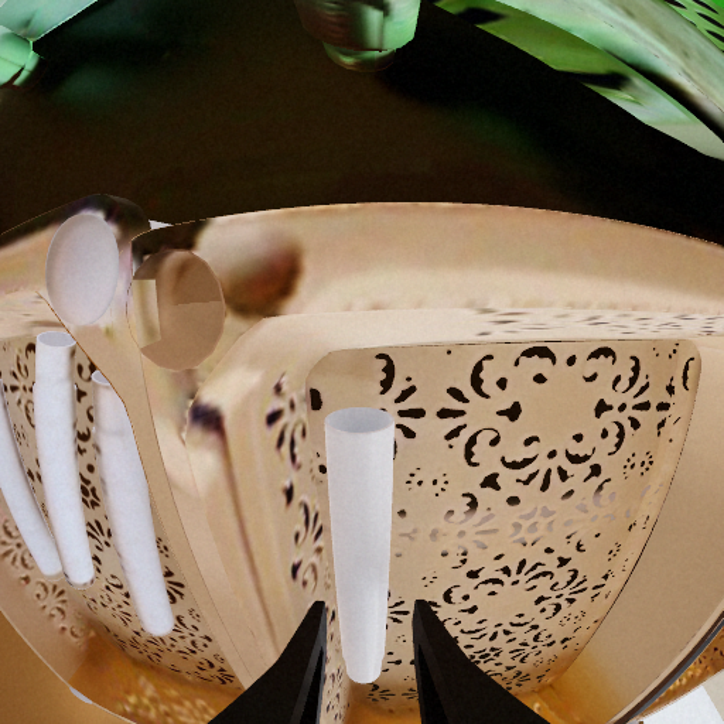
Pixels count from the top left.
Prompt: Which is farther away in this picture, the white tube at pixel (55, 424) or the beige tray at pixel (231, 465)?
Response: the white tube

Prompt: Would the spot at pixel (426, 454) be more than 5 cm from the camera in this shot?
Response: yes

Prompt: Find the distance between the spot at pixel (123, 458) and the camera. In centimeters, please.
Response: around 9.6 cm

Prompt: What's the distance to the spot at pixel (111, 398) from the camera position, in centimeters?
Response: around 9.0 cm

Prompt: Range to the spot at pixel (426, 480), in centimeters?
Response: around 10.9 cm

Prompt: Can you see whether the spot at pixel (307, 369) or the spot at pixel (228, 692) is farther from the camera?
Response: the spot at pixel (228, 692)

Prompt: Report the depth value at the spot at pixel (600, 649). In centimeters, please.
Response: around 12.4 cm

